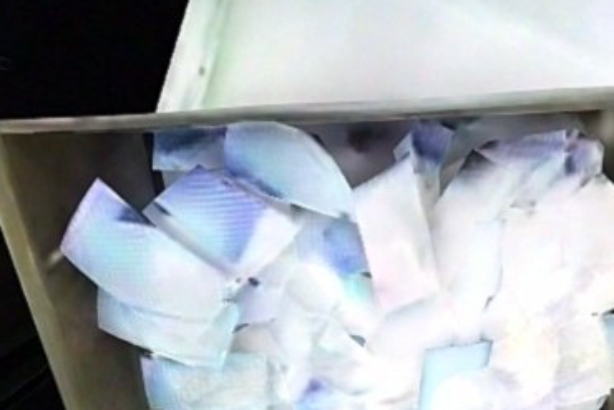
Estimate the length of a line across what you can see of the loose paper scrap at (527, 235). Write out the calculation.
Physical size ≈ 2.3 cm
Edges: (522, 273), (532, 210)
Size in pixels = √((532 - 522)² + (273 - 210)²) = 64 px
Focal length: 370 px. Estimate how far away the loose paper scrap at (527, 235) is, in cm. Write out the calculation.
Distance = focal length × physical size / size in pixels = 370 × 2.3 / 64 = 13.3 cm
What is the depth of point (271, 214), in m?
0.11
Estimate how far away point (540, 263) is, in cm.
13.7
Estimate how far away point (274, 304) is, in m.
0.13
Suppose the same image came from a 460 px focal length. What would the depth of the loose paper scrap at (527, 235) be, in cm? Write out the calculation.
Distance = focal length × physical size / size in pixels = 460 × 2.3 / 64 = 16.5 cm
